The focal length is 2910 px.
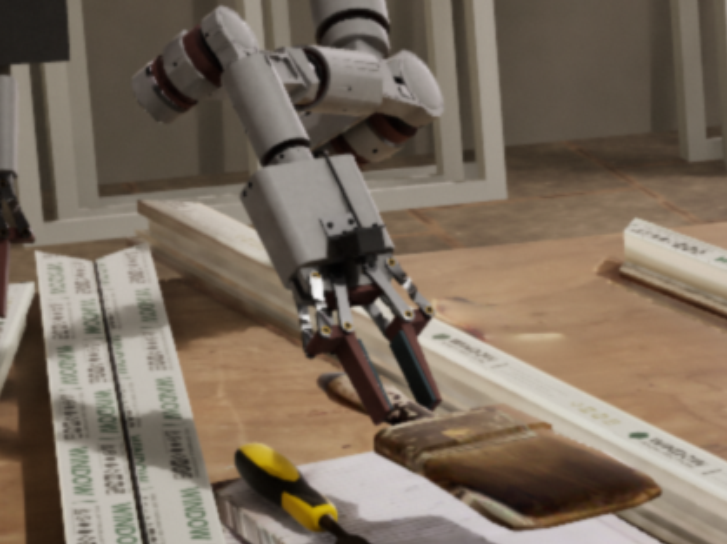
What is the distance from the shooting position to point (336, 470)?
219.2 cm

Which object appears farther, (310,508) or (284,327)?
(284,327)

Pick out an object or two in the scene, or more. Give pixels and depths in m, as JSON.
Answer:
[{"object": "paint brush", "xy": [508, 445], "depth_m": 1.961}, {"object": "chisel", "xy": [272, 487], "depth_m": 2.106}, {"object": "short white profile", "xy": [719, 284], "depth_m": 2.618}]

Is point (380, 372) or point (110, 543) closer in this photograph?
point (110, 543)

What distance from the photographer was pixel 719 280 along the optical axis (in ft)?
8.585

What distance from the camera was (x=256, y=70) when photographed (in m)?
2.143

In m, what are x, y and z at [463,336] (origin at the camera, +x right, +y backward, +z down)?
(0.083, -2.430, 0.054)

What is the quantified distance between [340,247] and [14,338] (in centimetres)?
51.4

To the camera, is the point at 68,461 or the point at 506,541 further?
the point at 68,461

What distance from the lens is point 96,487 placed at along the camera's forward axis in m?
2.123

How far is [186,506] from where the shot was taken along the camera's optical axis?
2078 mm

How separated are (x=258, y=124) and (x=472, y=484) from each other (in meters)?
0.370

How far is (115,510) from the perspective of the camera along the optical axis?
6.809 ft

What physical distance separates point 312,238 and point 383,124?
0.418 m

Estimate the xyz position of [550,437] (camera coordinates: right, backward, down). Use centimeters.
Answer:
(12.7, -197.9, 11.2)

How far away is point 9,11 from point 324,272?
740mm

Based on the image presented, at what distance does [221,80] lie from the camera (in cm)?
216.0

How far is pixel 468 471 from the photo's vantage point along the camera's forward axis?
6.276ft
